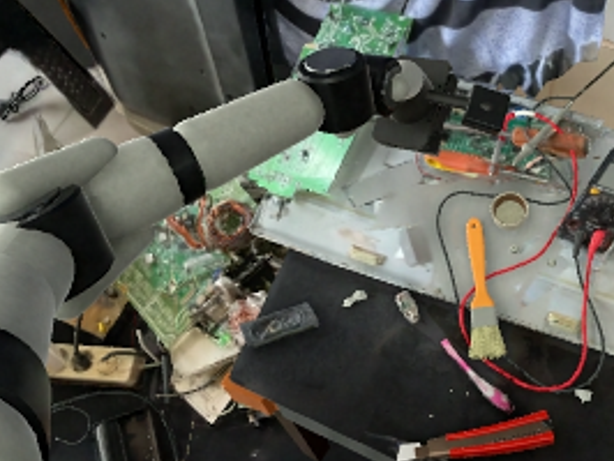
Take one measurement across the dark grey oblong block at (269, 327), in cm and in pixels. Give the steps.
Real size ≈ 8.7 cm
Endpoints: (244, 336), (313, 313)
Size in the image = √((313 - 244)² + (336 - 313)²) = 73 px
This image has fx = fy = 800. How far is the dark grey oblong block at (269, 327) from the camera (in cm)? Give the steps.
Depth = focal length × real size / size in the image = 800 × 8.7 / 73 = 95.3 cm
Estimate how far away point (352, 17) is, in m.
1.126
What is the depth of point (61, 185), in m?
0.574
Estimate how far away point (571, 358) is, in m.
0.952
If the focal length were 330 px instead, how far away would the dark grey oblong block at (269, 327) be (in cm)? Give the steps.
Depth = focal length × real size / size in the image = 330 × 8.7 / 73 = 39.3 cm
